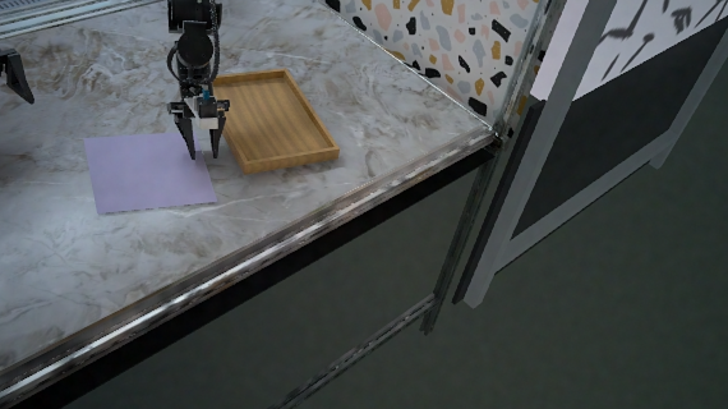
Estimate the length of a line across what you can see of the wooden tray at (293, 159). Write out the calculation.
True span ≈ 18.0 cm
Edge pixels: (249, 167), (339, 152)
Span in the image = √((339 − 249)² + (167 − 152)²) = 91 px
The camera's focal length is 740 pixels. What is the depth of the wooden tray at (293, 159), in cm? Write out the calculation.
Depth = focal length × true span ÷ span in the image = 740 × 18.0 ÷ 91 = 146.4 cm
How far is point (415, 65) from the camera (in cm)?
178.8
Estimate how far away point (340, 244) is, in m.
1.391
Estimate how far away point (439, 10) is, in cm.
166.9
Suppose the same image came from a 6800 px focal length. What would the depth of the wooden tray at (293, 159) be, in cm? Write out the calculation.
Depth = focal length × true span ÷ span in the image = 6800 × 18.0 ÷ 91 = 1345.1 cm
